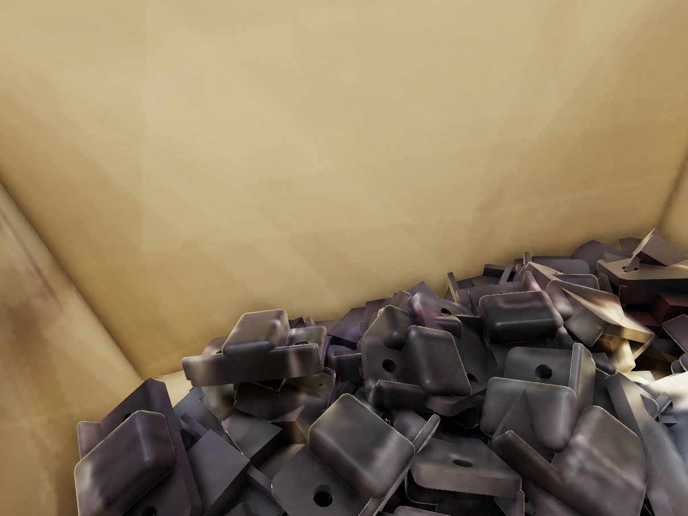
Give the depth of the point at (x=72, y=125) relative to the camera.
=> I'd say 2.9 inches.
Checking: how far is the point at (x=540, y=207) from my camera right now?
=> Maybe 4.1 inches.
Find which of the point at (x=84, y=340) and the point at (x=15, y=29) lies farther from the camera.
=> The farther one is the point at (x=84, y=340).
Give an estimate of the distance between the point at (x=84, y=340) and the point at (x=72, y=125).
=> Approximately 2.0 inches.
